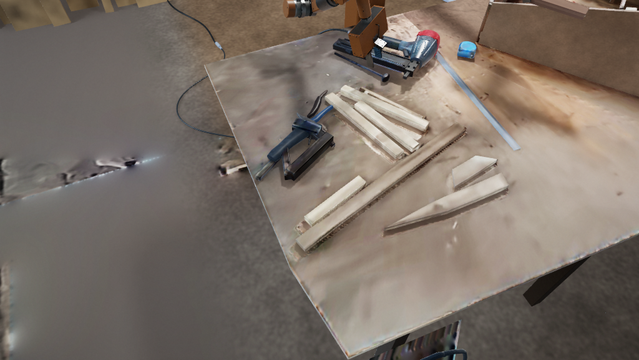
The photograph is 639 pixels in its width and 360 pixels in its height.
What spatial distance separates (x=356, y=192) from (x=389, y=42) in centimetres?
69.9

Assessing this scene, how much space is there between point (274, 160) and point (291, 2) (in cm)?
59.9

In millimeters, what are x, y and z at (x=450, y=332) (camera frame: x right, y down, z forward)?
(309, 358, 1004)

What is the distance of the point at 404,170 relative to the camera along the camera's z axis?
4.291ft

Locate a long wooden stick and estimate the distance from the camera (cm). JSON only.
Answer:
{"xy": [355, 205], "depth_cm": 123.0}

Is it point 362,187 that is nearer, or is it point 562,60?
point 362,187

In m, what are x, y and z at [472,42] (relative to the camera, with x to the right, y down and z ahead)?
(0.601, -0.537, 1.676)

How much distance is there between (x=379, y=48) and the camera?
1449 millimetres

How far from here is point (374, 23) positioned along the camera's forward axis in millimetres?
1400

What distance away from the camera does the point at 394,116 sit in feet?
4.79

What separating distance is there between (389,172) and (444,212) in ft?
0.67

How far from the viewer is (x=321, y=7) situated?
4.752 ft

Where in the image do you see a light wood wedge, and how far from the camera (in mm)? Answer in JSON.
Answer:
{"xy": [492, 185], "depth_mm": 1272}

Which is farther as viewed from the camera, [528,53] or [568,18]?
[528,53]

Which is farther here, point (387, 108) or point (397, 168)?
point (387, 108)

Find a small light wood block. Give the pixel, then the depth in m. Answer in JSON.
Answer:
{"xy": [479, 166], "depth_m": 1.321}

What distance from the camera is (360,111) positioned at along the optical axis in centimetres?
148.0

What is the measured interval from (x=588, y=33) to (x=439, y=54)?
50.3 centimetres

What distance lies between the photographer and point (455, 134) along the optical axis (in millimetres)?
1400

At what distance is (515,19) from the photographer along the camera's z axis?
1585 mm
